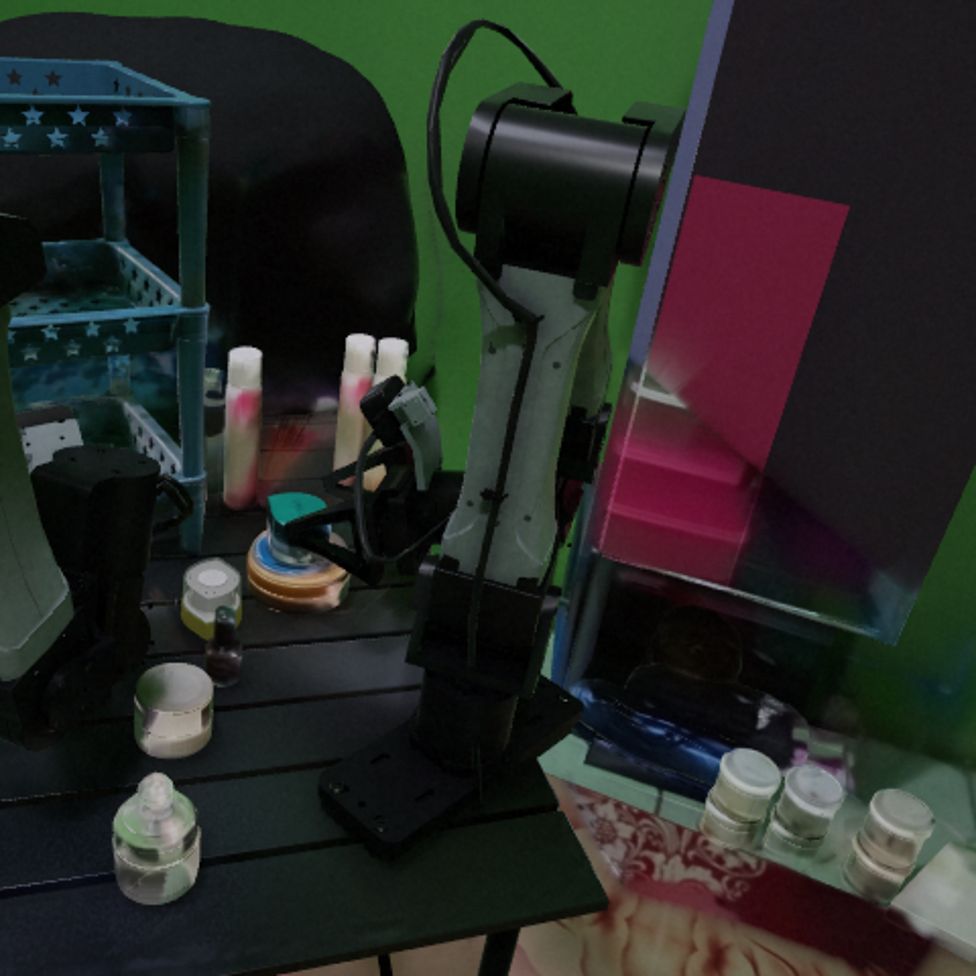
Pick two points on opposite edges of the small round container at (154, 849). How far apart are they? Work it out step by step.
True size ≈ 4.5 cm
Endpoints: (114, 849), (199, 849)
Apparent size = 199 − 114 = 85 px
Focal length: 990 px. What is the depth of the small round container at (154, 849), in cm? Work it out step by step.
Distance from the camera = focal length × true size ÷ apparent size = 990 × 4.5 ÷ 85 = 52.4 cm
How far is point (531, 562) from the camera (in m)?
0.57
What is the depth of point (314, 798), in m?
0.63
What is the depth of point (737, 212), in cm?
106.5
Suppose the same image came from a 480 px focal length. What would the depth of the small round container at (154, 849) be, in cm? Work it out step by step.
Distance from the camera = focal length × true size ÷ apparent size = 480 × 4.5 ÷ 85 = 25.4 cm
